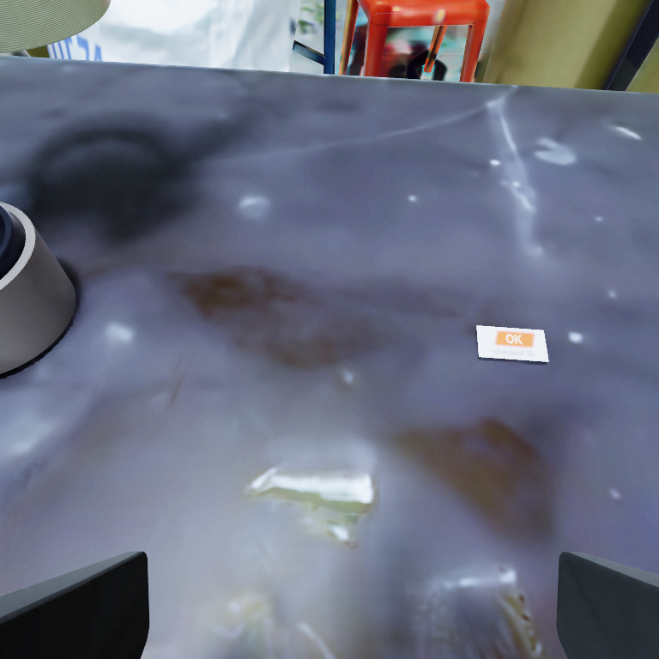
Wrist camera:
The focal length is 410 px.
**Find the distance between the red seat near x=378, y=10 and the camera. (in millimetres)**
It's roughly 1341 millimetres from the lens.

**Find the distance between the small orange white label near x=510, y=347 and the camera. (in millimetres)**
It's roughly 234 millimetres from the lens.

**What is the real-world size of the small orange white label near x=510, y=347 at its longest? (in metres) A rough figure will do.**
It comes to about 0.04 metres.

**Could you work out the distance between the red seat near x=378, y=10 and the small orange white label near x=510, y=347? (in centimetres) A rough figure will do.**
Straight line: 152 centimetres.

